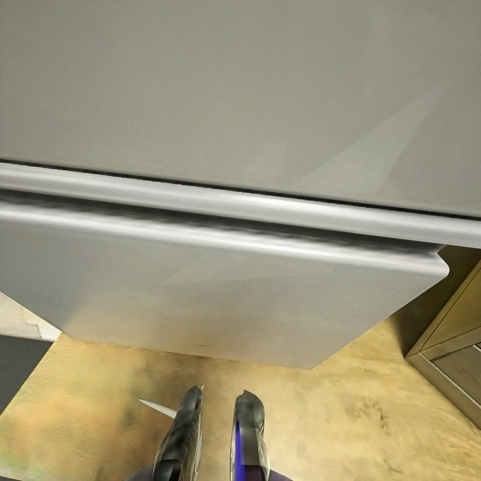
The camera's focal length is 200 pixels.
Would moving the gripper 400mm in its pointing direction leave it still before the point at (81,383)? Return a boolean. false
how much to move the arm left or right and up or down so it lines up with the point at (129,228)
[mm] left: 61mm, up: 83mm
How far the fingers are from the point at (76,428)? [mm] 354mm
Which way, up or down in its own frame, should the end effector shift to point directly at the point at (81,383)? down
